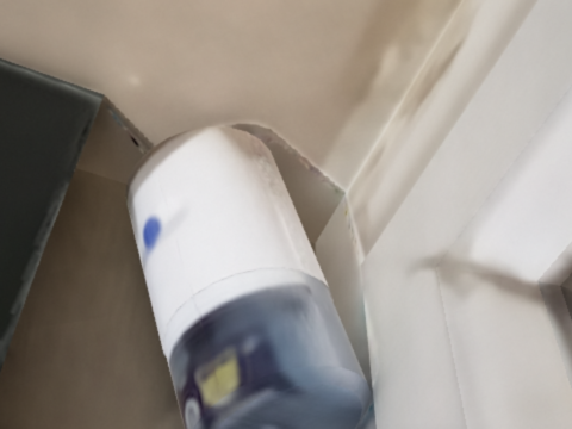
Question: Can you tell how far the spot at (x=129, y=308) is from the camera? In inches, please. Roughly is fine.
Answer: 11 inches

Question: How long would a straight line from the spot at (x=2, y=114) to the spot at (x=197, y=151) be? In inches, please. Roughly is fine.
Answer: 2 inches

Question: Is the spot at (x=136, y=373) set back farther from the camera than the spot at (x=361, y=160)?
Answer: no

